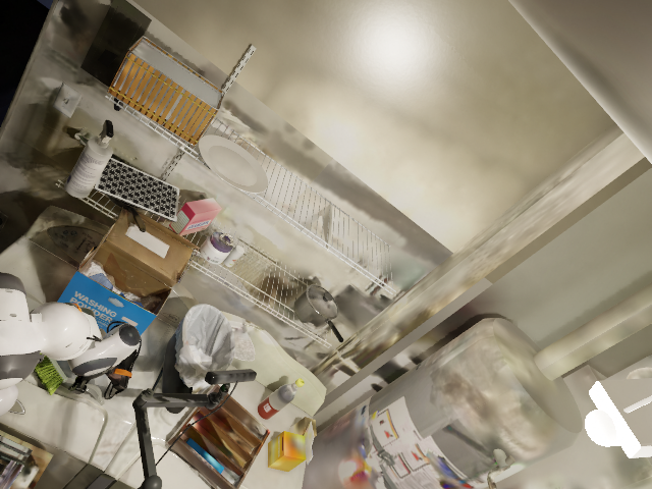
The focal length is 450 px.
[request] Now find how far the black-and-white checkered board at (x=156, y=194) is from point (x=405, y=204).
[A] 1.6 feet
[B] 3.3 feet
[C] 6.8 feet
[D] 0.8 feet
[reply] [B] 3.3 feet
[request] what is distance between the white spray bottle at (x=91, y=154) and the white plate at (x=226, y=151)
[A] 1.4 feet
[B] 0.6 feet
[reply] [A] 1.4 feet
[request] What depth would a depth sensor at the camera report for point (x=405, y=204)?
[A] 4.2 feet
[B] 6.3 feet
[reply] [B] 6.3 feet
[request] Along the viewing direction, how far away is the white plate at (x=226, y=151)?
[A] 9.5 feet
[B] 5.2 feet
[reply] [B] 5.2 feet
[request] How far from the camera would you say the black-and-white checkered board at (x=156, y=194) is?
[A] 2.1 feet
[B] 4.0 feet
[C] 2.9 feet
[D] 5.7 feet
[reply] [D] 5.7 feet
